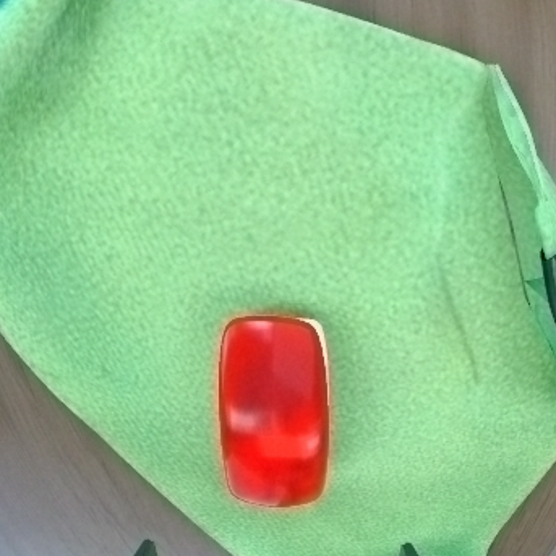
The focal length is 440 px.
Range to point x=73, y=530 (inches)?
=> 6.9 in
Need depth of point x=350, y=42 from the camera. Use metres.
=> 0.091 m
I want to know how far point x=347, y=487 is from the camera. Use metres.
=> 0.149 m
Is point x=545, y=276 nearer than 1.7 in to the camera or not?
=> No
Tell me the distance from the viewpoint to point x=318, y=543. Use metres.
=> 0.164 m
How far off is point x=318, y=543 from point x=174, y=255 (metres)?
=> 0.135 m
